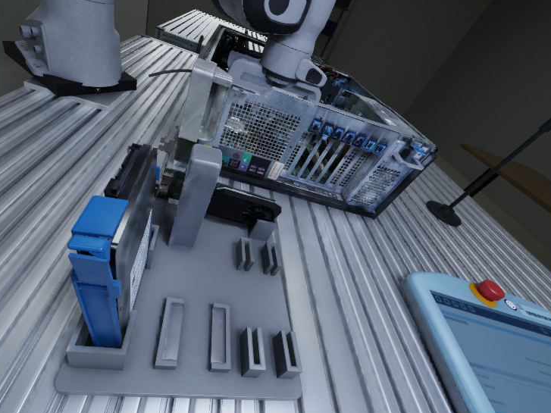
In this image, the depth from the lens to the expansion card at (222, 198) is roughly 29.9 centimeters.
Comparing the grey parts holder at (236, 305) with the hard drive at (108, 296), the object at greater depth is the grey parts holder.
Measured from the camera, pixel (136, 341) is 21.0 centimeters away.
